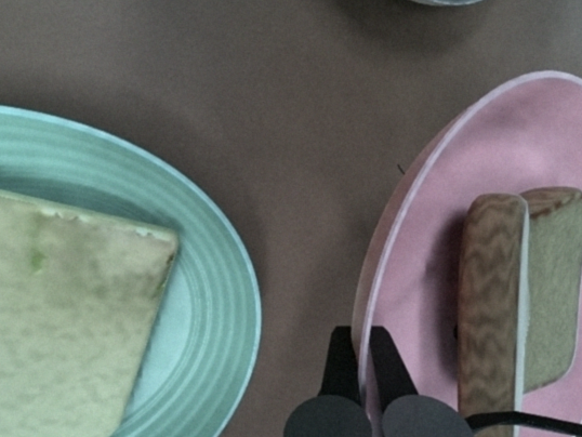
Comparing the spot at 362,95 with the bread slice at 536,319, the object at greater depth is the spot at 362,95.
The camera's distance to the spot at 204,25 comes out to sixteen centimetres.
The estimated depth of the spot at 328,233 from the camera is twenty centimetres.
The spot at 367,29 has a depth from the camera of eighteen centimetres.
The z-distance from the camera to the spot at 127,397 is sixteen centimetres.
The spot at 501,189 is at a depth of thirteen centimetres.
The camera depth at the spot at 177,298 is seventeen centimetres.
